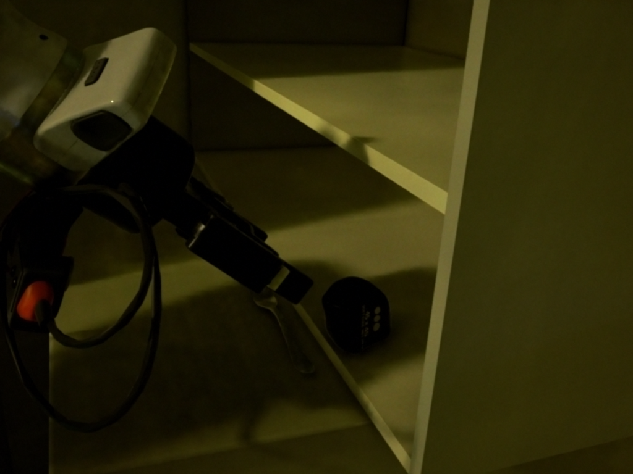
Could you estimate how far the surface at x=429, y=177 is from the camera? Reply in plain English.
From where the picture was taken, the surface at x=429, y=177 is about 37.2 cm away.
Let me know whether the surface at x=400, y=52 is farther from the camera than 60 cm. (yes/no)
Yes
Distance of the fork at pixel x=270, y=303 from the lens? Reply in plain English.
The fork at pixel x=270, y=303 is at a depth of 62.2 cm.
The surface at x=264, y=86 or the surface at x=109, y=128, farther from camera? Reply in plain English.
In this photo, of the surface at x=264, y=86 and the surface at x=109, y=128, the more distant one is the surface at x=264, y=86.
